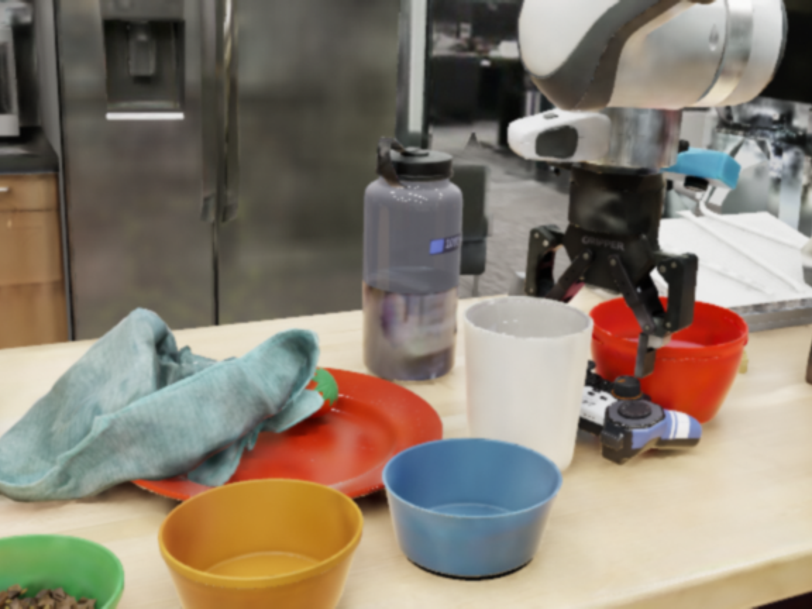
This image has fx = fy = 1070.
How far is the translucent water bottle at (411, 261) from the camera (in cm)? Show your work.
Real span ~ 18.2 cm
Edges: (409, 380), (413, 182)
Span in the image = sqrt((413 - 409)**2 + (380 - 182)**2) = 198 px
Distance = focal length * real span / span in the image = 1070 * 18.2 / 198 = 98.4 cm
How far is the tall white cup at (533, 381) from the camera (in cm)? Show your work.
Real span ~ 9.0 cm
Edges: (465, 371), (583, 389)
Span in the image = sqrt((583 - 465)**2 + (389 - 371)**2) = 119 px
Distance = focal length * real span / span in the image = 1070 * 9.0 / 119 = 80.9 cm
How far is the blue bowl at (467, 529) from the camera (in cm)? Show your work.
Real span ~ 10.3 cm
Edges: (390, 509), (552, 509)
Span in the image = 552 - 390 = 162 px
Distance = focal length * real span / span in the image = 1070 * 10.3 / 162 = 68.0 cm
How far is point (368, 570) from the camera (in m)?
0.685
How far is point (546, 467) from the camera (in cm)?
73.0
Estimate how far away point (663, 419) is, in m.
0.835
